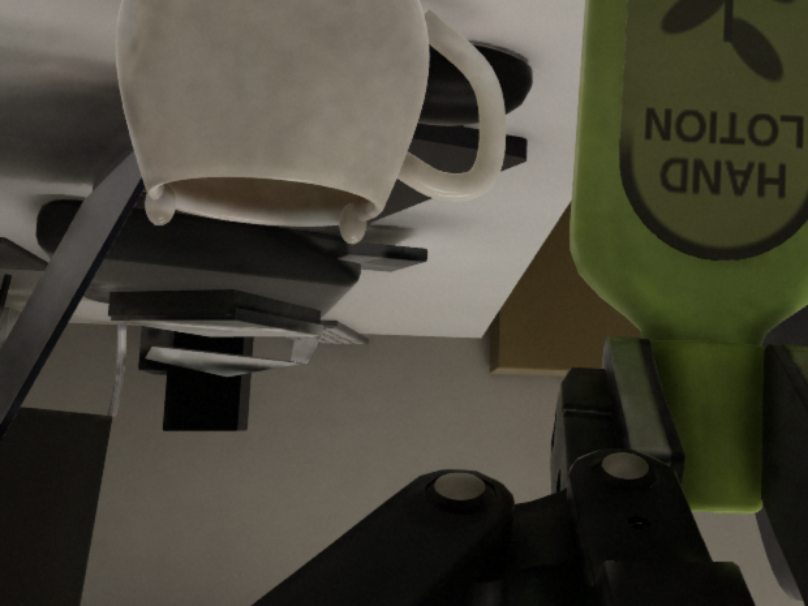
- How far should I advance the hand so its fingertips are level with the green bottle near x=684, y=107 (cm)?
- Estimated 1.1 cm.
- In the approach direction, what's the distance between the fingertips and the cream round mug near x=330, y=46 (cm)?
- 22.2 cm ahead.
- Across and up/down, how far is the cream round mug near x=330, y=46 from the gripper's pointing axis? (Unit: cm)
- It's 8.9 cm to the left and 1.6 cm up.
